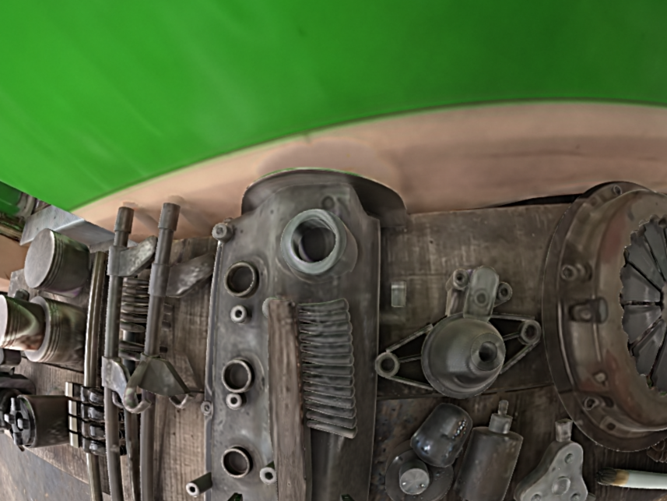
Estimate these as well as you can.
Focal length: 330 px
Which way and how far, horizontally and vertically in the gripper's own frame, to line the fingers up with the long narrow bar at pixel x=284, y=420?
Left by 0.4 cm / up by 2.3 cm.

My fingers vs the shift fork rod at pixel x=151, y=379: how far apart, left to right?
Left by 11.9 cm.

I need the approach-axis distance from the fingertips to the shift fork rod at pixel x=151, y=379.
About 12.4 cm.

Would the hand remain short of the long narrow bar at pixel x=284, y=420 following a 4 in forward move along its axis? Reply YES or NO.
NO.

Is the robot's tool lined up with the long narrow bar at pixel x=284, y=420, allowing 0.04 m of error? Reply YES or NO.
YES.

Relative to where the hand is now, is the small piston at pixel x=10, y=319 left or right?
Left.

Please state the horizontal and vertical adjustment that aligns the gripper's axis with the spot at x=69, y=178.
Left by 19.5 cm / up by 19.0 cm.

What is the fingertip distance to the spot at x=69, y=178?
About 29.0 cm.

